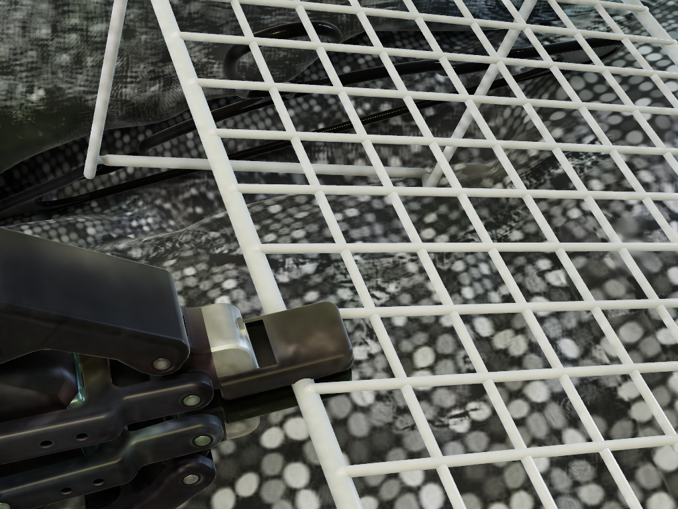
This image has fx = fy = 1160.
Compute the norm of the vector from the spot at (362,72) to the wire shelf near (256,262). Approximately 29.4 cm.
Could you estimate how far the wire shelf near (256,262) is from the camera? Approximately 34.6 cm.
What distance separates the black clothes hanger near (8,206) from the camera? Approximately 68.9 cm.
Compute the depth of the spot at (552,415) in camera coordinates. Approximately 57.3 cm.
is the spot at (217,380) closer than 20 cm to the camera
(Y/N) N.
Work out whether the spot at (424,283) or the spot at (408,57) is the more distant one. The spot at (408,57).
